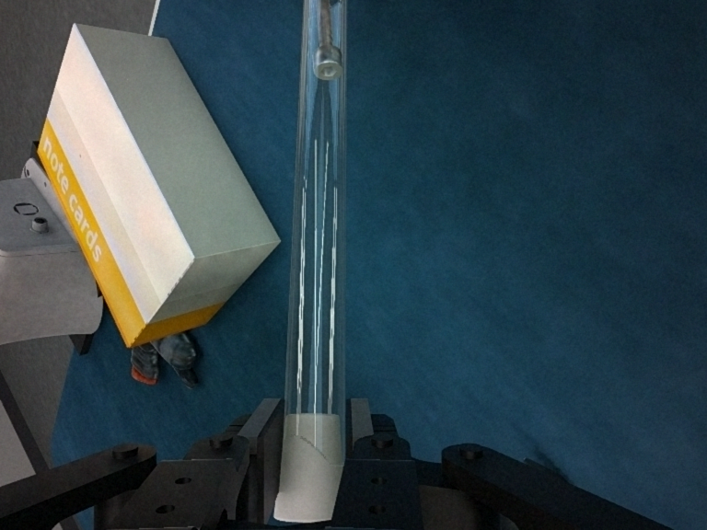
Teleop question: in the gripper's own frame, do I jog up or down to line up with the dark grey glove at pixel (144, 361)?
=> Down.
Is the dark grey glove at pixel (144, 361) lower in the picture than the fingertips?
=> No.
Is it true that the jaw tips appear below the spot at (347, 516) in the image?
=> No.
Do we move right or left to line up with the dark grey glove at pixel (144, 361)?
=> Left.
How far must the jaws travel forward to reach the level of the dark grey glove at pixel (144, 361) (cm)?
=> Approx. 34.0 cm.
